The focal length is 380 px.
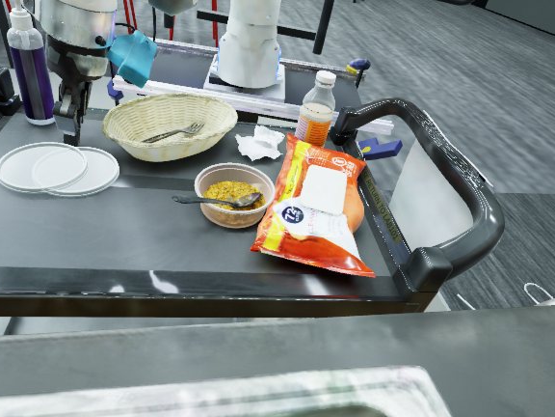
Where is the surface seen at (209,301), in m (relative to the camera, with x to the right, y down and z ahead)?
(-0.079, 0.108, 0.445)

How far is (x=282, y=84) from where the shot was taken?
3.287ft

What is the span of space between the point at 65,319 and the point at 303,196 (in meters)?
0.551

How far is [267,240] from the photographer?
1.625 feet

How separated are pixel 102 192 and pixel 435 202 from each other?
0.536 meters

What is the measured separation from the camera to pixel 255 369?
359mm

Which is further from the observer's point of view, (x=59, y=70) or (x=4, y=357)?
(x=59, y=70)

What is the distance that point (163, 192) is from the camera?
1.895 feet

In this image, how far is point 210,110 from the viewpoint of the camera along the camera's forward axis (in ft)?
2.413

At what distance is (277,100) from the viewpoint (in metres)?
0.939

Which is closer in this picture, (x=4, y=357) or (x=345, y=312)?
(x=4, y=357)

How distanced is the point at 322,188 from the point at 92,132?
1.360ft

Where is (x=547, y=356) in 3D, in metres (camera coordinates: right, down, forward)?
(0.298, 0.163, 0.432)

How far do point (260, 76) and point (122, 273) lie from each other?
24.20 inches

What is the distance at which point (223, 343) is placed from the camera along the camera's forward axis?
373 mm

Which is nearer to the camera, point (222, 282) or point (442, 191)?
point (222, 282)

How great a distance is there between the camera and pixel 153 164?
62.6cm

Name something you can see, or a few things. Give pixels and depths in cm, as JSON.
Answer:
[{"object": "plastic tub", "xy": [259, 178], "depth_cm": 59.5}, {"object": "clear bottle", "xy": [311, 119], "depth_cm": 69.0}, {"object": "plastic lids", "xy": [48, 177], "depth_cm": 54.2}, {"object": "white lid", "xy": [107, 169], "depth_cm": 59.0}, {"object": "beige woven basket", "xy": [171, 116], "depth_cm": 71.3}]
